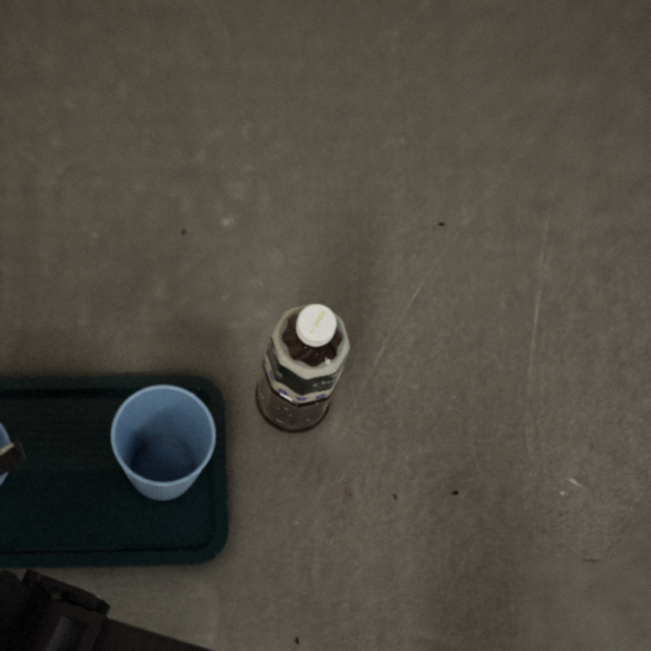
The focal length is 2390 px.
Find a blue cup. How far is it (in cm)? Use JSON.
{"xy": [169, 451], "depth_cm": 198.9}
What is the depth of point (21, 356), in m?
2.011
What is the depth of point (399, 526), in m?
1.999
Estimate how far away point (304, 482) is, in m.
2.002
